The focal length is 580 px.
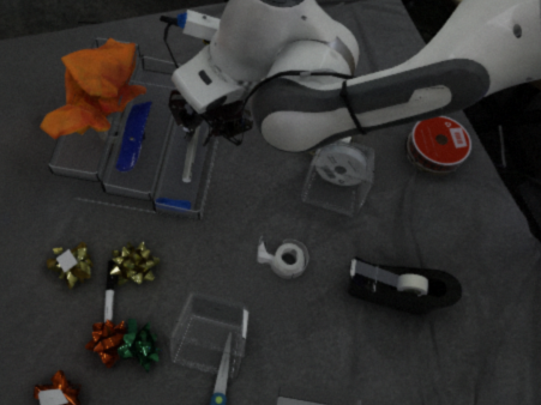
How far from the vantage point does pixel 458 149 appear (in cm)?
97.7

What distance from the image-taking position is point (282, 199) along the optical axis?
954mm

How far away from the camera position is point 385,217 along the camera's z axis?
0.958 metres

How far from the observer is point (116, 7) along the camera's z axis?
6.725ft

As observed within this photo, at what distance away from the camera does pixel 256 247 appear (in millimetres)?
912

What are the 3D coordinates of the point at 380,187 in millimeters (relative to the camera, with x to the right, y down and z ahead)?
(183, -25, 984)

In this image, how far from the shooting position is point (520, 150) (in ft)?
6.144

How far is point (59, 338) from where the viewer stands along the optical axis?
0.815m

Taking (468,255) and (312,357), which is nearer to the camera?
(312,357)

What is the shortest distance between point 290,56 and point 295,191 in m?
0.330

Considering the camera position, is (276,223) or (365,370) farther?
(276,223)

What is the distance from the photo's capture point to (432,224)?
964 millimetres

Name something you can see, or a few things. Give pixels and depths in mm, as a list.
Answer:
- black tape dispenser (370, 278): 860 mm
- orange cloth (92, 85): 865 mm
- clear plastic container (316, 186): 969 mm

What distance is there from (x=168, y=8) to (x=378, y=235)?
1.463 m

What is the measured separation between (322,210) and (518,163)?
3.751 feet

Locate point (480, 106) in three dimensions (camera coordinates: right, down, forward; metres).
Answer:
(0.708, -0.328, 2.010)

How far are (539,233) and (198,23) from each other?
644mm

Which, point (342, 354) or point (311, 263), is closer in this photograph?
point (342, 354)
